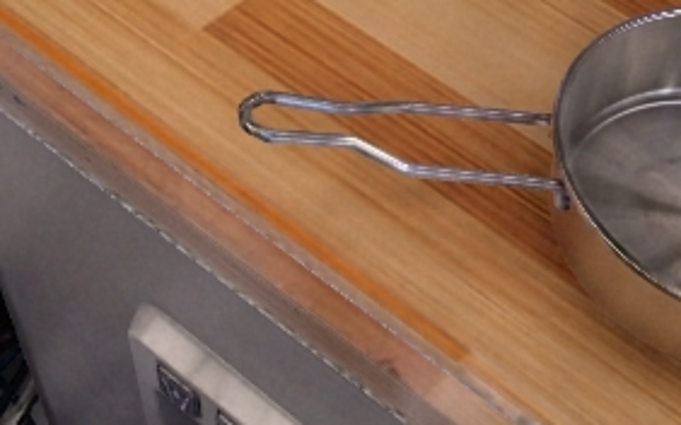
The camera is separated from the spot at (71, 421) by 60 cm.
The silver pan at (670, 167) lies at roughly 29 cm from the camera.
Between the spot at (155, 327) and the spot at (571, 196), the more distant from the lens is the spot at (155, 327).
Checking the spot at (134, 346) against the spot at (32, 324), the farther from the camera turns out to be the spot at (32, 324).
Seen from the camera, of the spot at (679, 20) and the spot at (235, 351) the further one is the spot at (235, 351).
